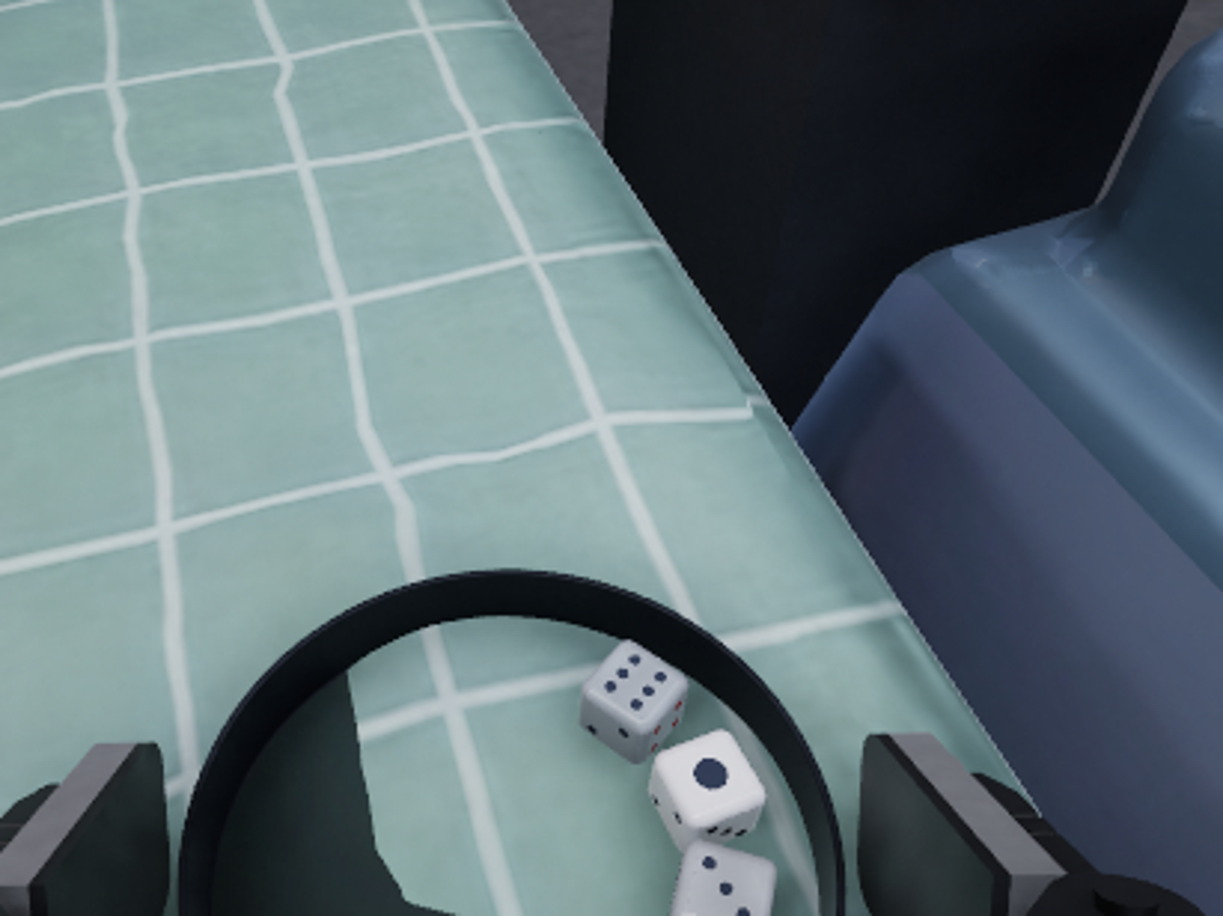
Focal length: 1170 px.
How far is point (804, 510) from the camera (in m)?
0.195
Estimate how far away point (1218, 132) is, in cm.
28.5
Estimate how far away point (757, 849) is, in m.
0.155
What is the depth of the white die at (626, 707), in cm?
16.1
